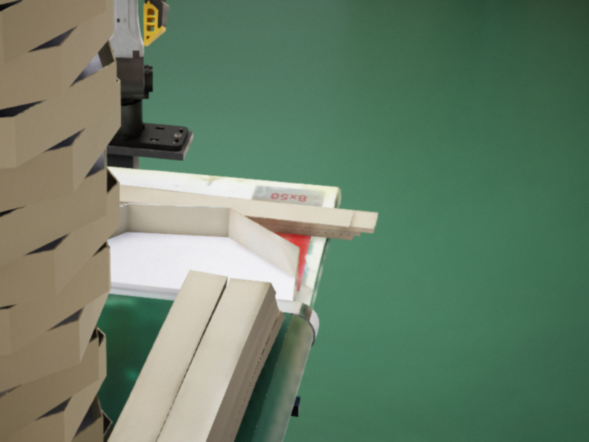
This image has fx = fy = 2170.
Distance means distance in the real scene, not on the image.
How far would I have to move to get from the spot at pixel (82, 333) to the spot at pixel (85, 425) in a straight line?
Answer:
Approximately 0.20 m
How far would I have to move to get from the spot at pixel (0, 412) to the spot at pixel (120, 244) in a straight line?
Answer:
Approximately 1.01 m
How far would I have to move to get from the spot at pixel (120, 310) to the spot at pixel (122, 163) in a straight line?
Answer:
Approximately 0.80 m
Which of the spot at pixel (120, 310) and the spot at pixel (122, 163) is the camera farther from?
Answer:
The spot at pixel (122, 163)
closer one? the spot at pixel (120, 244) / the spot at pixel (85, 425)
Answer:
The spot at pixel (85, 425)
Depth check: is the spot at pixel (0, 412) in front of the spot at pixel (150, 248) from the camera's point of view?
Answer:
Yes
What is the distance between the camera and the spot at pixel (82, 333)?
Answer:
Approximately 2.15 m
